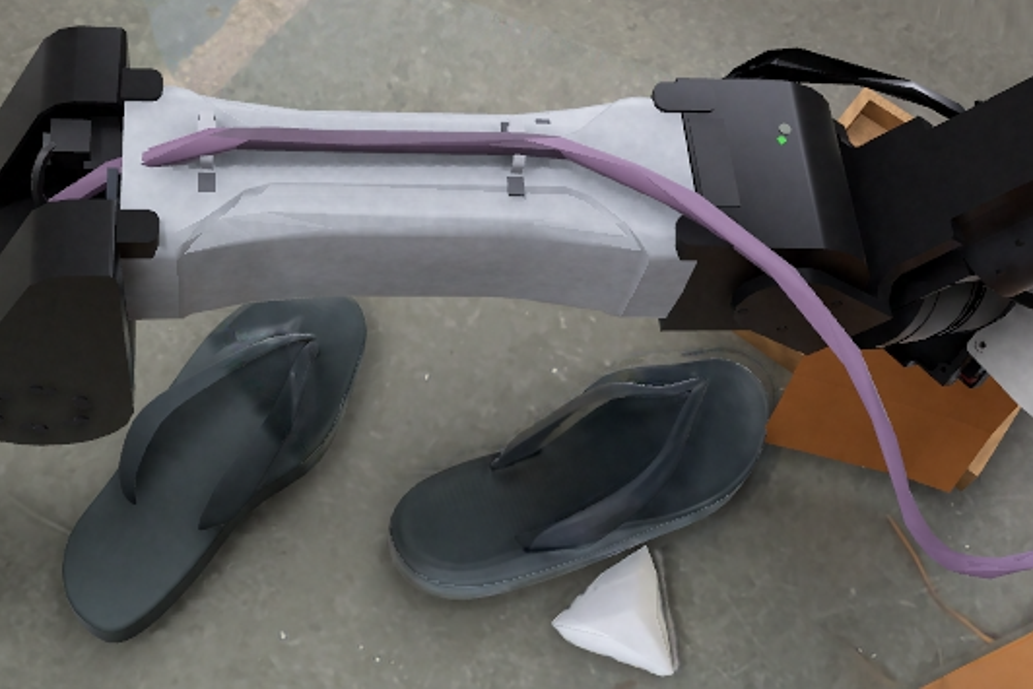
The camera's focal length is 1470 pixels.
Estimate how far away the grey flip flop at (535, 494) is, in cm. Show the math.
Actual span: about 24.8 cm
Edge pixels: (390, 553), (768, 400)
Span in pixels = sqrt((768 - 390)^2 + (553 - 400)^2) = 408 px
Depth = focal length * actual span / span in pixels = 1470 * 24.8 / 408 = 89.4 cm
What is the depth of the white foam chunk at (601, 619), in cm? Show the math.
Actual span: about 6.1 cm
Edge pixels: (555, 627), (663, 609)
Span in pixels = sqrt((663 - 555)^2 + (627 - 609)^2) = 109 px
Depth = focal length * actual span / span in pixels = 1470 * 6.1 / 109 = 82.3 cm
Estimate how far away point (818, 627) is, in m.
0.853
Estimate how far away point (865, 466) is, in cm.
88.9
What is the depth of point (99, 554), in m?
0.797
